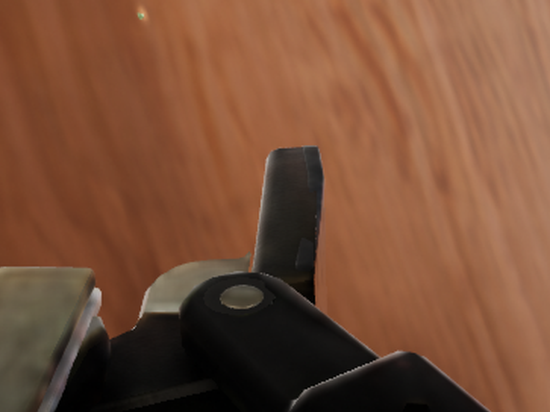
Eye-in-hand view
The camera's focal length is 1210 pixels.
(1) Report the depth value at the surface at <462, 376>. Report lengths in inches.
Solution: 12.4 in
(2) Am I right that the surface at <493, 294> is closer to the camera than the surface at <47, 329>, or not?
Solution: no
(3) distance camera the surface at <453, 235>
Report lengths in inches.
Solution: 12.4 in
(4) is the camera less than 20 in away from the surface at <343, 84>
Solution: yes
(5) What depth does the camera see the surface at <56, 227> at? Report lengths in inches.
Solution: 12.7 in
